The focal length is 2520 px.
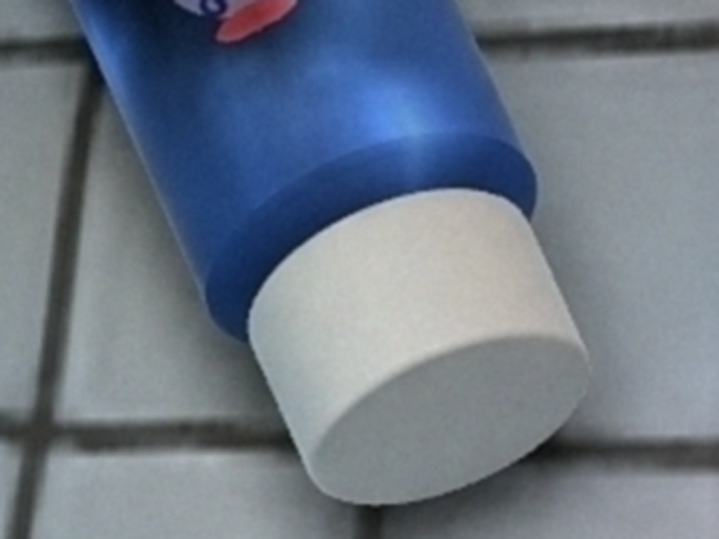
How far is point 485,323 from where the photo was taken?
8.81 inches

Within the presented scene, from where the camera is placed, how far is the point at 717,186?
259mm

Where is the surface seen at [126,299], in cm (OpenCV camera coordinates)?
(-2.5, 0.3, 26.8)

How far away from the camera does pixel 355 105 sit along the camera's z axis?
23.3cm

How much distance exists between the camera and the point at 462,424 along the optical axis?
0.23 metres

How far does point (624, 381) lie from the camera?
0.25 meters

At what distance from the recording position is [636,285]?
0.841 ft

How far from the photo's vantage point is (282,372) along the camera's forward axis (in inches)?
9.14

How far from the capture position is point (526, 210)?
247 millimetres

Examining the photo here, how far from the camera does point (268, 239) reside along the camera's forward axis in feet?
0.77

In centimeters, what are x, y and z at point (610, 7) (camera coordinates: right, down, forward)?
(2.7, -2.8, 27.0)
